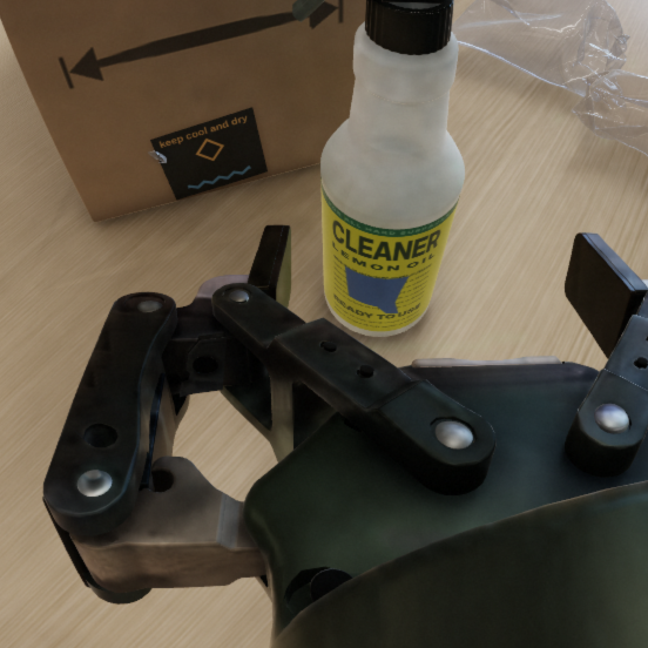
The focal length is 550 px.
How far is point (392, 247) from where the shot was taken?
0.793 feet

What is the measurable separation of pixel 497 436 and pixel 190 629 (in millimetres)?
236

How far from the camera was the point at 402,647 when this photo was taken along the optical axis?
1.60 inches

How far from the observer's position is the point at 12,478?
0.927ft

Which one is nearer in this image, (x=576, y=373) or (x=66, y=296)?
(x=576, y=373)

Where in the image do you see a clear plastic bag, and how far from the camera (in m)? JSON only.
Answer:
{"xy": [513, 31], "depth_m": 0.386}

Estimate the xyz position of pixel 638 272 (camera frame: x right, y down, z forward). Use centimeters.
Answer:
(21.8, -2.5, 34.2)

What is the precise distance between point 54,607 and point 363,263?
0.811 ft

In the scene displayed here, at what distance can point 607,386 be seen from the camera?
82 mm

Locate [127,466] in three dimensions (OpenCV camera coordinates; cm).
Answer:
(-2.8, 2.2, 7.5)

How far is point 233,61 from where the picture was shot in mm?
290

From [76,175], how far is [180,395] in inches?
10.44

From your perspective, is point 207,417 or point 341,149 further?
point 207,417

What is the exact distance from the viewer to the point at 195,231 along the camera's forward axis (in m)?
0.36

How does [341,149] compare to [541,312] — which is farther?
[541,312]

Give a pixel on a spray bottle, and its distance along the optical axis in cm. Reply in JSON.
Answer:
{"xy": [398, 208], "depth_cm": 22.1}

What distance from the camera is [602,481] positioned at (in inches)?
2.96

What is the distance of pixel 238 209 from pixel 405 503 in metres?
0.32

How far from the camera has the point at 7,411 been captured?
0.30 m
